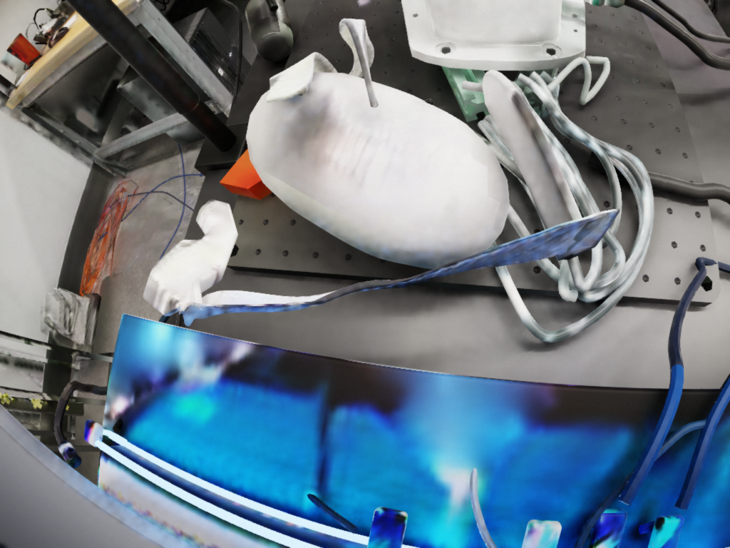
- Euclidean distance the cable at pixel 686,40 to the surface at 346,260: 329 mm
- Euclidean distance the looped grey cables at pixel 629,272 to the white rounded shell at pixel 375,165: 160 mm
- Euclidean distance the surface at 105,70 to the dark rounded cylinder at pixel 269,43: 1997 mm
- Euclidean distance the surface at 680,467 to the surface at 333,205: 202 mm
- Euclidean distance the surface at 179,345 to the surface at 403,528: 145 mm
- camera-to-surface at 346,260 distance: 263 mm
